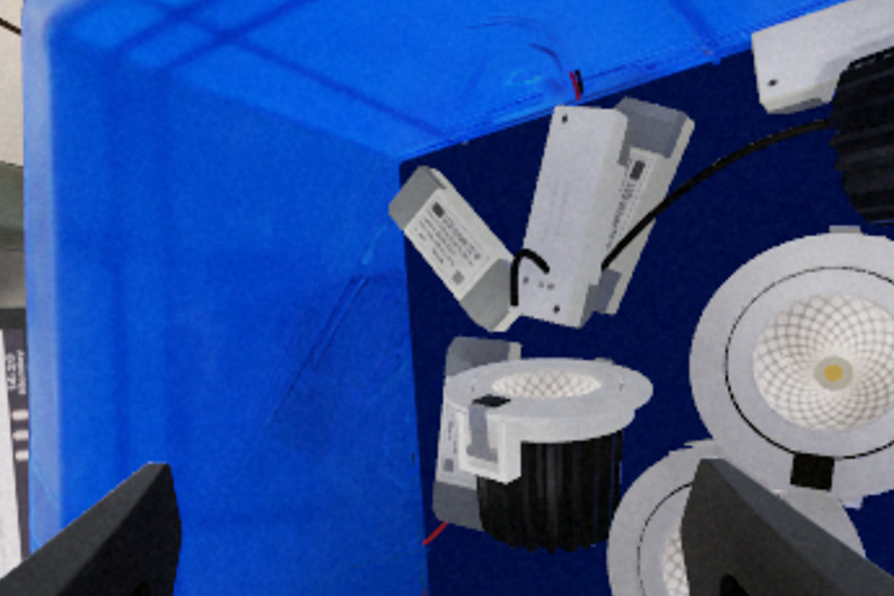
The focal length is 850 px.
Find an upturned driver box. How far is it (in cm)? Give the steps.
Pixel: (584, 200)
Endpoints: (548, 321), (597, 109)
Size in the image = √((597 - 548)² + (321 - 109)²) = 218 px
Actual size ≈ 9.1 cm
Depth = focal length · actual size / size in the image = 850 · 9.1 / 218 = 35.5 cm
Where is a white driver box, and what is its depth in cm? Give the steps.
Pixel: (478, 247)
Endpoints: (435, 271), (486, 227)
Size in the image = √((486 - 435)² + (271 - 227)²) = 67 px
Actual size ≈ 3.3 cm
Depth = focal length · actual size / size in the image = 850 · 3.3 / 67 = 41.9 cm
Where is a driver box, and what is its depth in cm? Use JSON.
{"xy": [643, 167], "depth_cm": 36.5}
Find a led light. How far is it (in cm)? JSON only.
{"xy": [817, 387], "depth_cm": 29.3}
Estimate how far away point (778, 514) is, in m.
0.092
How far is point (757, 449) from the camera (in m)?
0.280
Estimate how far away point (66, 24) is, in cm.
29.7
